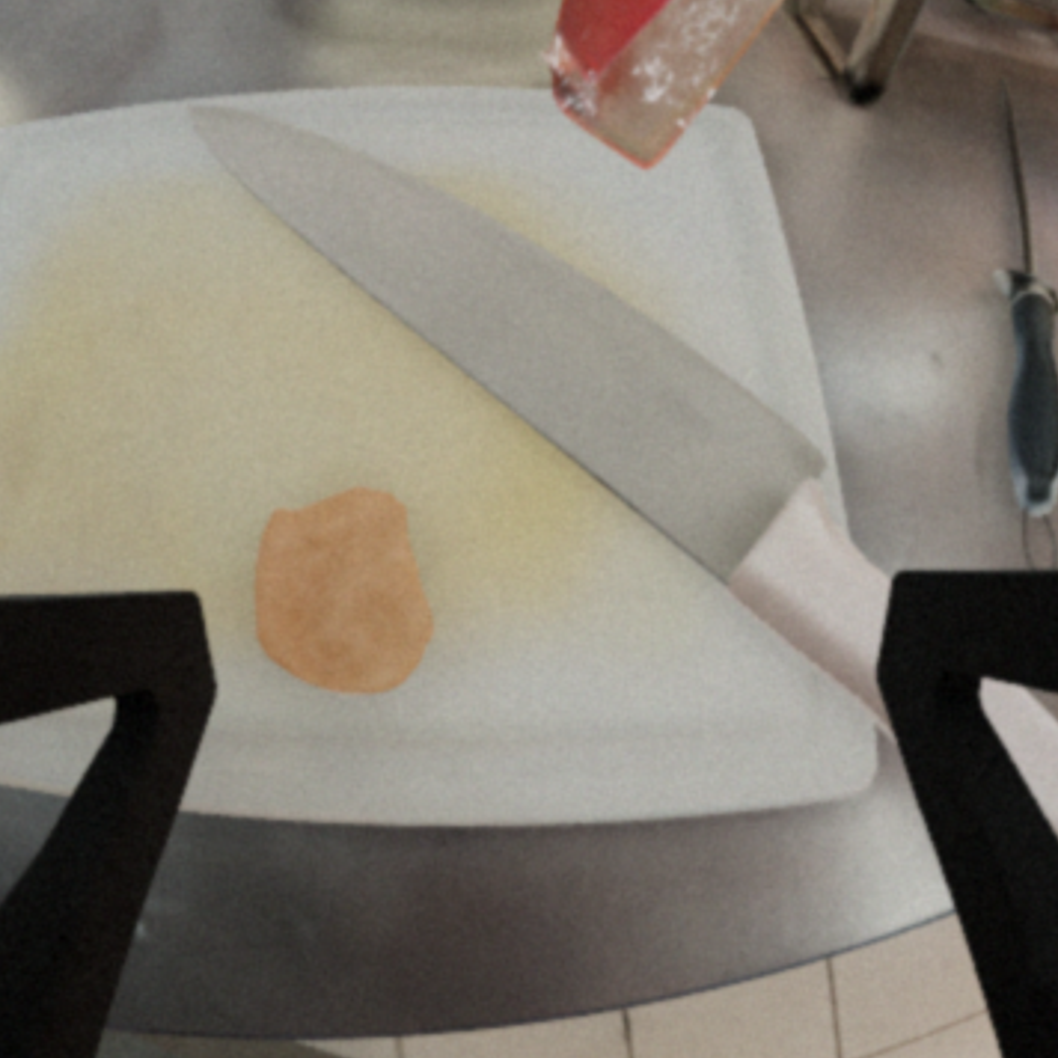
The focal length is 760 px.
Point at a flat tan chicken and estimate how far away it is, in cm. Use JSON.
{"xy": [352, 586], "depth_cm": 16.7}
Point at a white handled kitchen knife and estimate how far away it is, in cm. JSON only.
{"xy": [794, 578], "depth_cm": 17.8}
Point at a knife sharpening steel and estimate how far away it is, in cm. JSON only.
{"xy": [1044, 429], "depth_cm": 21.1}
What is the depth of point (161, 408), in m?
0.20
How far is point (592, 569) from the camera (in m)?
0.19
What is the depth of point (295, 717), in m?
0.17
